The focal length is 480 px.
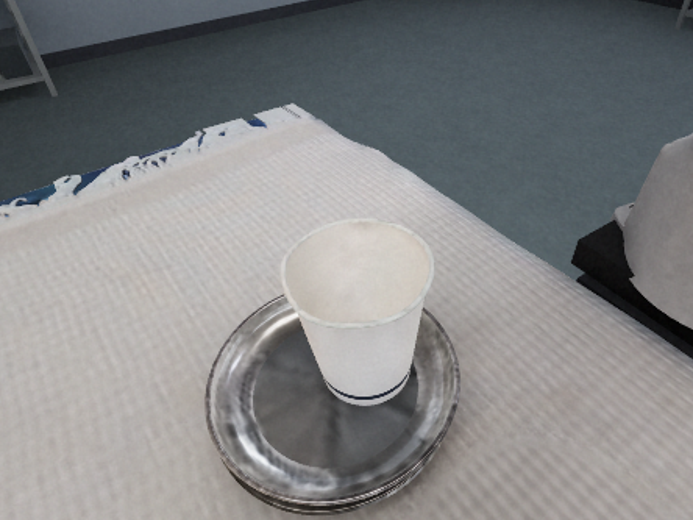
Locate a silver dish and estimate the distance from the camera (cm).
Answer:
[273,366], 29.7 cm

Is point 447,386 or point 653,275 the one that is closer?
point 447,386

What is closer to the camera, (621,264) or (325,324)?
(325,324)

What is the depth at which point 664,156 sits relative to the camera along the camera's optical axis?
339 millimetres

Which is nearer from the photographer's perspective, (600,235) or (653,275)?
(653,275)

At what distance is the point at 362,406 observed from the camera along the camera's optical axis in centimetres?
27.1

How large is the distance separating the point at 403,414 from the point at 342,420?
3.3 centimetres

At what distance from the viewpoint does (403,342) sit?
23.4 cm

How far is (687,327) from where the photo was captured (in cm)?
33.0

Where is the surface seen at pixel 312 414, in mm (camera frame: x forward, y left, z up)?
(271, 18, -85)

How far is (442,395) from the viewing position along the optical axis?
26.6 cm

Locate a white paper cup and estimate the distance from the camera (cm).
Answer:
[341,283], 28.2 cm

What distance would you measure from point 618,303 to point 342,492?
26.3 cm

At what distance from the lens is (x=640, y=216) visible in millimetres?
359

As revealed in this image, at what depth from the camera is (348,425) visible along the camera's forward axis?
264mm

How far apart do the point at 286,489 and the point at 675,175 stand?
1.042 feet

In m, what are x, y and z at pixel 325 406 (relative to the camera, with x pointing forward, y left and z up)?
(0.273, 0.011, -0.081)

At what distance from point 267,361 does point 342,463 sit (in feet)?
0.262

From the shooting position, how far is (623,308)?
36.2 cm
